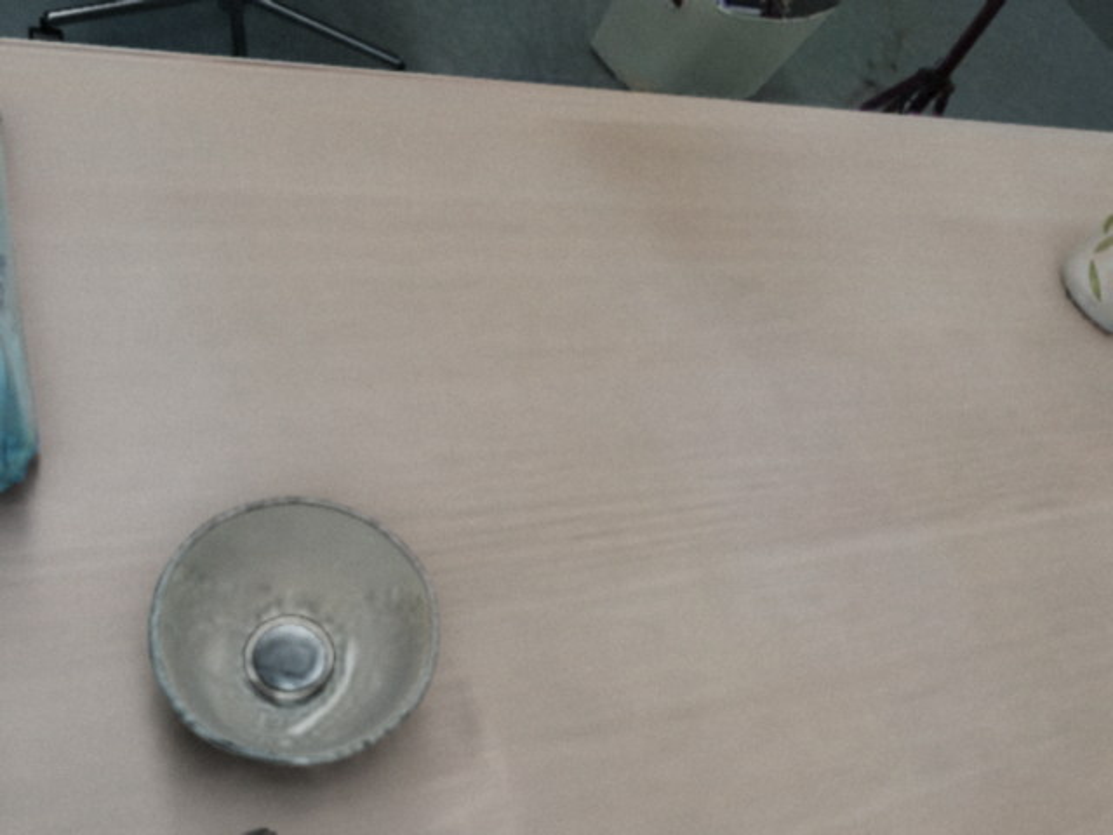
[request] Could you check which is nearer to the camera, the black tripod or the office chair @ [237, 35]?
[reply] The closer one is the office chair.
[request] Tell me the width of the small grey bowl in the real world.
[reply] About 0.07 m.
